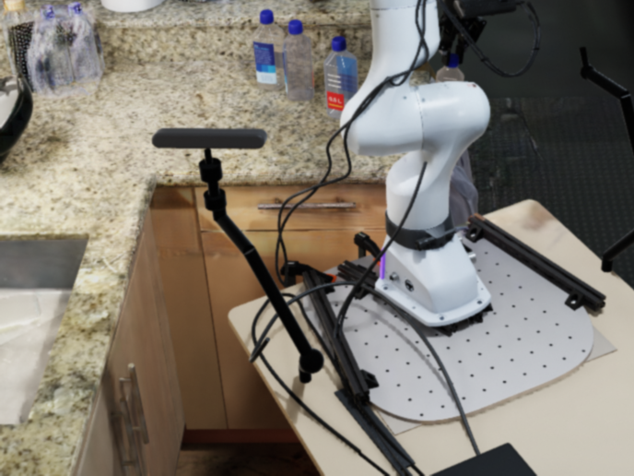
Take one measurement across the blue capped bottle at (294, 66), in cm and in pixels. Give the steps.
True size ≈ 6.2 cm
Edge pixels: (283, 67), (312, 65)
Size in the image = √((312 - 283)² + (67 - 65)²) = 29 px
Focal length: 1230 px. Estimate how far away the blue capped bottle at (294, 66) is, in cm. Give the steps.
Distance = focal length × true size / size in the image = 1230 × 6.2 / 29 = 263.0 cm
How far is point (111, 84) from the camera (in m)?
2.825
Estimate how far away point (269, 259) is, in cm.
266.3
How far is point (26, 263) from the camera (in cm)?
241.4
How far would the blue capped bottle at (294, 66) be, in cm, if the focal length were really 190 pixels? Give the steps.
Distance = focal length × true size / size in the image = 190 × 6.2 / 29 = 40.6 cm
